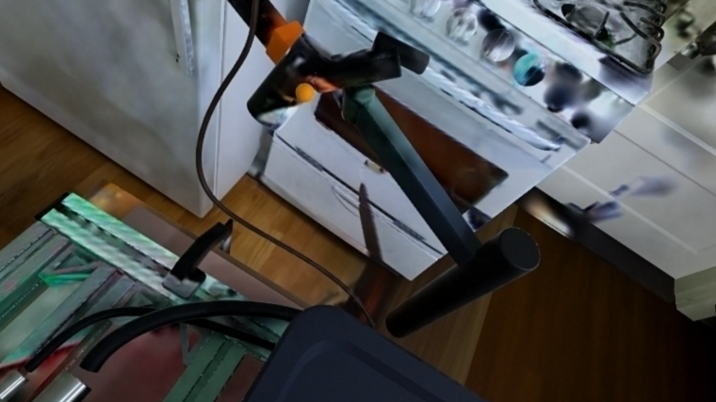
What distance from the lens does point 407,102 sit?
85.3cm

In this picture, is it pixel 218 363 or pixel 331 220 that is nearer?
pixel 218 363

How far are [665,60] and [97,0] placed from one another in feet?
4.409

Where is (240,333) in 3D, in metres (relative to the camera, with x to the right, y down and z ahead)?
(-0.112, 0.126, 0.397)

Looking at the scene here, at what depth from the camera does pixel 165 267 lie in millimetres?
425

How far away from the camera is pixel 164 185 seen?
1.167m

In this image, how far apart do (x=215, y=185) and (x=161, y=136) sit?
0.254m

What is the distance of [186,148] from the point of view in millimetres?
942

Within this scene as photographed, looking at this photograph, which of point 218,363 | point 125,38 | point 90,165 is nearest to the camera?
point 218,363

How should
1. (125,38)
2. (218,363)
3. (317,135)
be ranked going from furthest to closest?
(317,135) → (125,38) → (218,363)

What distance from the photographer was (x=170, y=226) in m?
0.475

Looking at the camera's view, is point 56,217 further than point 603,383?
No

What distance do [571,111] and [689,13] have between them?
61.7cm

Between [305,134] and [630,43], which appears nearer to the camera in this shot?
[630,43]

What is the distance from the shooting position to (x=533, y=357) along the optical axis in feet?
4.581

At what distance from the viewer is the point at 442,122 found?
33.25 inches

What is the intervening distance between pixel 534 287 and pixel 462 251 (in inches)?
53.55

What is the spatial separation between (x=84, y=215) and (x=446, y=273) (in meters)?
0.363

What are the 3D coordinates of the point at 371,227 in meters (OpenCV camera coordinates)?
(0.041, 0.077, 1.235)

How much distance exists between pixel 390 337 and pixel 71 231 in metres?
1.025

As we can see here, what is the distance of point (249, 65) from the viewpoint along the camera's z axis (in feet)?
2.871

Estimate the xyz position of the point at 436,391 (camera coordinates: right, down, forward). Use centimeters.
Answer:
(5.6, 13.5, 29.8)

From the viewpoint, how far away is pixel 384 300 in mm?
1323
